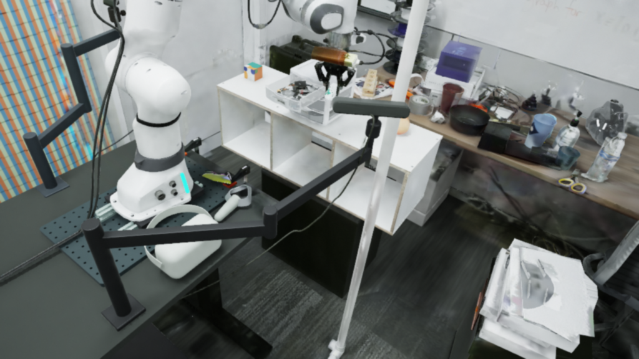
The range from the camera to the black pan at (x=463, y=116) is 6.1 feet.
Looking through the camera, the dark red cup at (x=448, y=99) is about 5.9 feet away.
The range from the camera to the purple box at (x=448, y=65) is 6.0 feet.
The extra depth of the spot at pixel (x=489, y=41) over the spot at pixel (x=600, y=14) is 1.1 feet.
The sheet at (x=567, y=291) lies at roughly 4.1 feet from the camera.
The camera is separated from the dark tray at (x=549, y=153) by 5.4 feet.
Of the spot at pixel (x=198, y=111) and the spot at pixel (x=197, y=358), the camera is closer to the spot at pixel (x=197, y=358).
